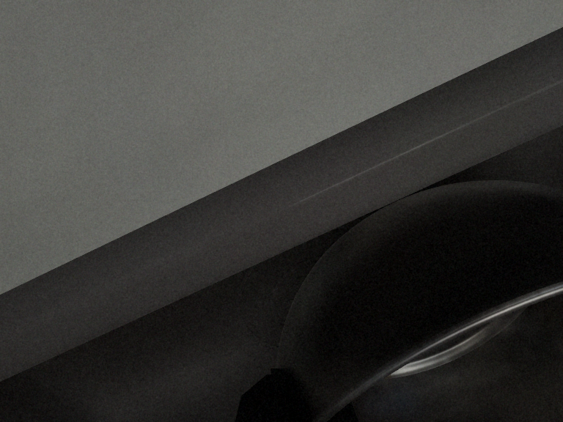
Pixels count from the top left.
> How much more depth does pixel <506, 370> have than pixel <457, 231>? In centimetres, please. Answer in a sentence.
Pixel <506, 370> is farther from the camera than pixel <457, 231> by 6.9 centimetres.
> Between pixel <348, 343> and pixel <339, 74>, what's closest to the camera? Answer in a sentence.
In the depth comparison of pixel <348, 343> and pixel <339, 74>, the closer one is pixel <339, 74>.
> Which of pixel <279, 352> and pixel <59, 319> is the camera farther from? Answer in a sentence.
Seen from the camera, of pixel <279, 352> and pixel <59, 319> the further one is pixel <279, 352>.
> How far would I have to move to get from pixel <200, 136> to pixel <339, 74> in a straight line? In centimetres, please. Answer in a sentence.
The distance separating pixel <200, 136> and pixel <339, 74> is roughly 2.1 centimetres.
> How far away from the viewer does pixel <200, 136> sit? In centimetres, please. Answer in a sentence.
Looking through the camera, pixel <200, 136> is about 5.9 centimetres away.
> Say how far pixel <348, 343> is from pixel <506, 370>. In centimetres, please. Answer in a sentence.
Measured in 3D, the distance from pixel <348, 343> to pixel <506, 370> is 10.5 centimetres.
